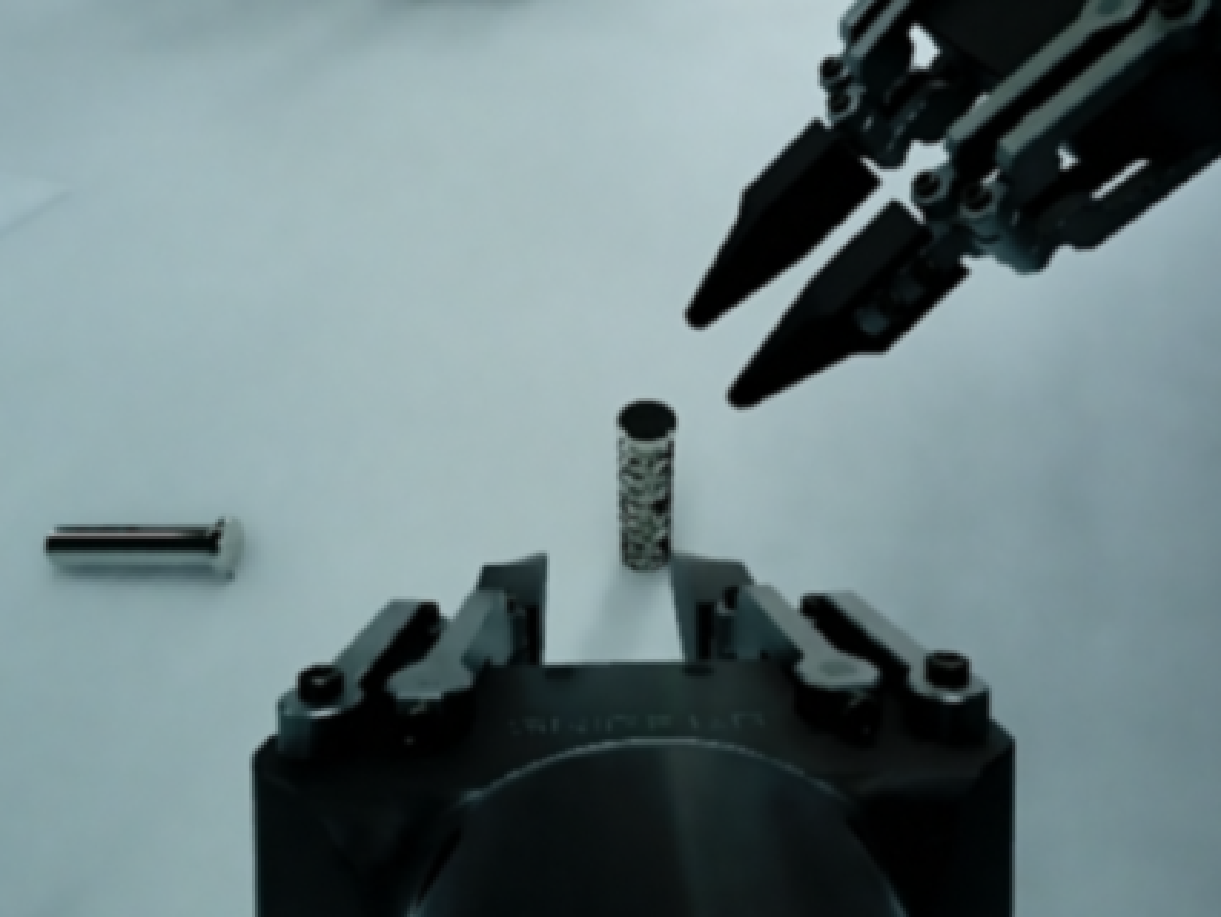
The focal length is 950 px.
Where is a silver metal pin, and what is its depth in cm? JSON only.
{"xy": [90, 548], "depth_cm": 29.6}
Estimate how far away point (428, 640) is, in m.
0.153
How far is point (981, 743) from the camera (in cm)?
11.5
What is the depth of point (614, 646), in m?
0.277
